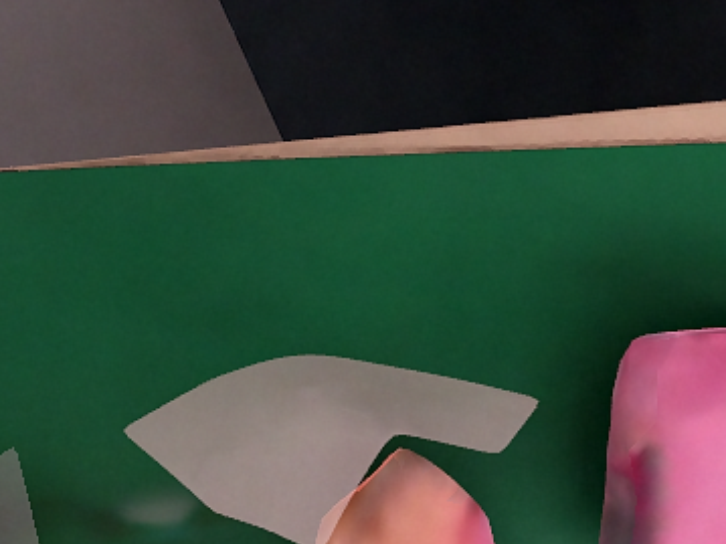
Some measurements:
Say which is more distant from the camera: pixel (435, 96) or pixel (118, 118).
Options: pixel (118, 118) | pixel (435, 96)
pixel (118, 118)
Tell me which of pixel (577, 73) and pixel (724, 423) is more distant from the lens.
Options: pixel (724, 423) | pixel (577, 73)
pixel (577, 73)
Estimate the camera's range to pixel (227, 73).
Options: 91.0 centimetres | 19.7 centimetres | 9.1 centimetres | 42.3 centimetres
91.0 centimetres
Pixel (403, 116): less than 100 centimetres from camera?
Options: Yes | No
Yes
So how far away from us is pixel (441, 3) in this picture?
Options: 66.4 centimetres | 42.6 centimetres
66.4 centimetres
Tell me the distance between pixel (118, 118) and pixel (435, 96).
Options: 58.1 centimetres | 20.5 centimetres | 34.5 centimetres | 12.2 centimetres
34.5 centimetres
